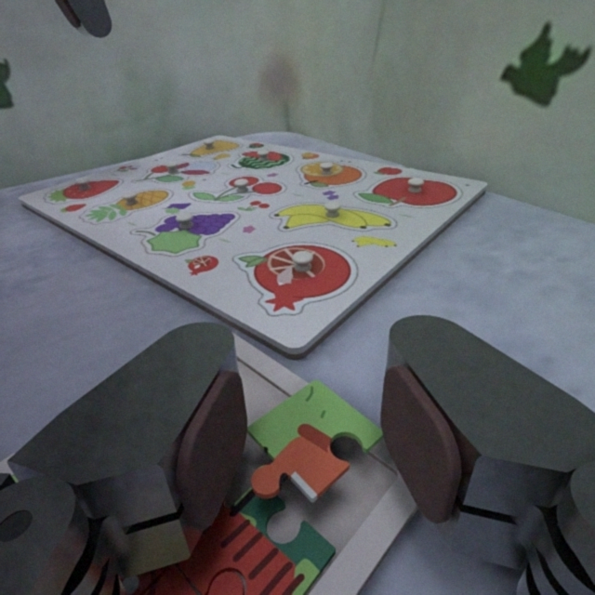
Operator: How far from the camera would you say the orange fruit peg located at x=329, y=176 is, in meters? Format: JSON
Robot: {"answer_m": 0.323}
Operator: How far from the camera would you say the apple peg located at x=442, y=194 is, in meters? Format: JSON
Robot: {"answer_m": 0.280}
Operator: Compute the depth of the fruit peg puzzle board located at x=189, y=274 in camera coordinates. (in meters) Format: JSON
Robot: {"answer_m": 0.212}
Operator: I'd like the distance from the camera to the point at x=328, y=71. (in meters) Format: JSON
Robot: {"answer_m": 0.437}
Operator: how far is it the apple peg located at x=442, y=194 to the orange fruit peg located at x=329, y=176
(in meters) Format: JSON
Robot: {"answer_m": 0.091}
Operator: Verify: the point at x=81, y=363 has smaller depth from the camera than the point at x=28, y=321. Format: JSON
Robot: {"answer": true}
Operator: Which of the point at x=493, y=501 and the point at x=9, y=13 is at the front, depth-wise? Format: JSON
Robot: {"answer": "point at x=493, y=501"}
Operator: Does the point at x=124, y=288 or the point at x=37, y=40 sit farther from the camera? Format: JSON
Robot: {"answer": "point at x=37, y=40"}
